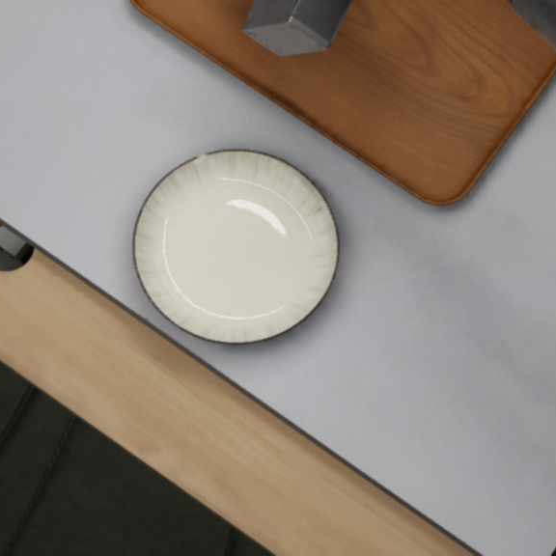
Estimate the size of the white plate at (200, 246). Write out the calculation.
Physical span ~ 18.1 cm
Edge pixels: (165, 317), (306, 176)
Span in pixels = sqrt((306 - 165)**2 + (317 - 176)**2) = 199 px
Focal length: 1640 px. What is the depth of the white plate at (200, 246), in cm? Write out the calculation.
Distance from the camera = focal length * physical span / span in pixels = 1640 * 18.1 / 199 = 149.2 cm
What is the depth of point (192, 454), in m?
1.437
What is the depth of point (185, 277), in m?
1.457
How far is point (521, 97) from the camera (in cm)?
152.3
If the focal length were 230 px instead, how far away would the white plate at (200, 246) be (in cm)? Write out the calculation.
Distance from the camera = focal length * physical span / span in pixels = 230 * 18.1 / 199 = 20.9 cm
